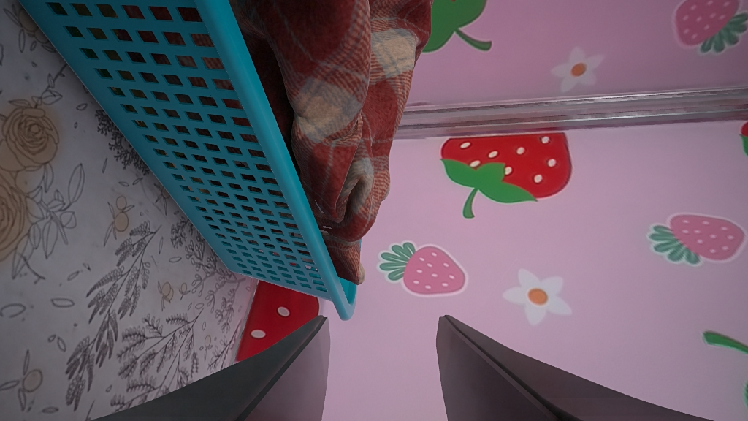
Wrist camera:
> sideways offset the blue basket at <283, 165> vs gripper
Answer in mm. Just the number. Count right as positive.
-47
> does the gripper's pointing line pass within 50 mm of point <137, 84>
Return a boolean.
False
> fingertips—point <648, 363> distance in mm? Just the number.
364
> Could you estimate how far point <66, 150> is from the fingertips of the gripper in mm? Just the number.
192
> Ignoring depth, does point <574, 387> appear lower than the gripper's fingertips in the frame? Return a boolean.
True
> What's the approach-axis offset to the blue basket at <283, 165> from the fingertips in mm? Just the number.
106
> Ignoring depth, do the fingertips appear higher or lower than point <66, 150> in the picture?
Lower
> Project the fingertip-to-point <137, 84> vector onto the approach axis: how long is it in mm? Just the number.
129
